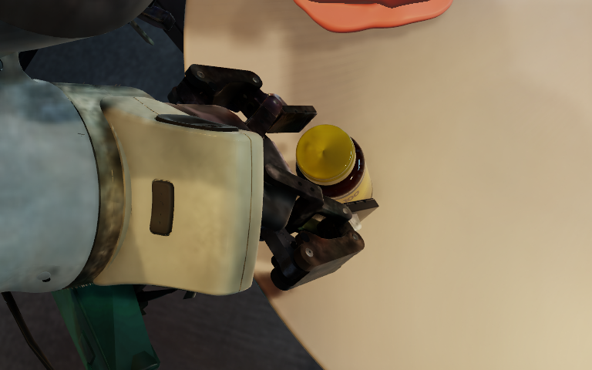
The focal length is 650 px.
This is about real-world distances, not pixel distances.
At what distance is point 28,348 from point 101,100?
1.640m

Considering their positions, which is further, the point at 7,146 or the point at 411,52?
the point at 411,52

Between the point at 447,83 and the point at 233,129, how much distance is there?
0.338 meters

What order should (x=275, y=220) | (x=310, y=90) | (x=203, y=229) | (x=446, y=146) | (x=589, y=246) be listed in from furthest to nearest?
(x=310, y=90) → (x=446, y=146) → (x=589, y=246) → (x=275, y=220) → (x=203, y=229)

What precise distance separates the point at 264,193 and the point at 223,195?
0.112 m

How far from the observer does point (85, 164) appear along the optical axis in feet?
0.791

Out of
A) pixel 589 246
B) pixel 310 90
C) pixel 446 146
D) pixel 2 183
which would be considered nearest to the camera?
pixel 2 183

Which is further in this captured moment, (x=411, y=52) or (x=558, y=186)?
(x=411, y=52)

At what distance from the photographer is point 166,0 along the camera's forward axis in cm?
98.7

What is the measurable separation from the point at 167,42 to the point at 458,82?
1436 millimetres

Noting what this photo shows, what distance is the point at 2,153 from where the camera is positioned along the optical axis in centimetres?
21.9

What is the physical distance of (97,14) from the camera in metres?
0.174

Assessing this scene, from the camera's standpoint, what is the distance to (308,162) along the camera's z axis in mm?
434

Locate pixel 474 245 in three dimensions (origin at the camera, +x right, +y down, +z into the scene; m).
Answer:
(0.139, 0.047, 0.507)

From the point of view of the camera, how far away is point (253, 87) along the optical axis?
1.360ft

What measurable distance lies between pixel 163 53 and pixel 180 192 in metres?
1.678

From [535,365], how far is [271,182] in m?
0.260

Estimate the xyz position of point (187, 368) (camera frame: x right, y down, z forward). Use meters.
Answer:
(-0.267, 0.454, 1.605)

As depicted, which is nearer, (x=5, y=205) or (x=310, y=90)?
(x=5, y=205)

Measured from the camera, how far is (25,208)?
0.739 ft

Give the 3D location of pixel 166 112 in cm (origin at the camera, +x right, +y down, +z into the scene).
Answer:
(-5.3, -3.0, 26.9)

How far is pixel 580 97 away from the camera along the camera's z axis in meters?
0.523

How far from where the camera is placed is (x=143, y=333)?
32.7cm
